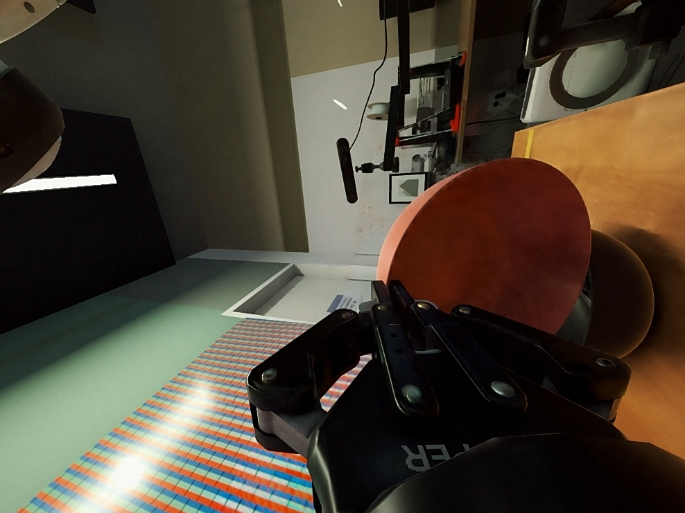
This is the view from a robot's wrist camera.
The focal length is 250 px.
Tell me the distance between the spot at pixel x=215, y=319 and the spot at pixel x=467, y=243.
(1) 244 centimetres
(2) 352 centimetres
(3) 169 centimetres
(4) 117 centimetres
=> (3)
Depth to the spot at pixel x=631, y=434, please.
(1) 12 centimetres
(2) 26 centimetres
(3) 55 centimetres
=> (2)
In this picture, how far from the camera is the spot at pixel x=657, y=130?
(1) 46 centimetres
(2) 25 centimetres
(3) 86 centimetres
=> (2)
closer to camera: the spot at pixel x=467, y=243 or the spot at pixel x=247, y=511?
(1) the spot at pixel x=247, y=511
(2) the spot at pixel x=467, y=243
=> (2)
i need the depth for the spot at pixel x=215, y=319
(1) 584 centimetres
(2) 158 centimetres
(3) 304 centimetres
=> (2)
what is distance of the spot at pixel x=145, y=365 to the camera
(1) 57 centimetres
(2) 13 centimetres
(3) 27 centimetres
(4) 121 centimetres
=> (4)
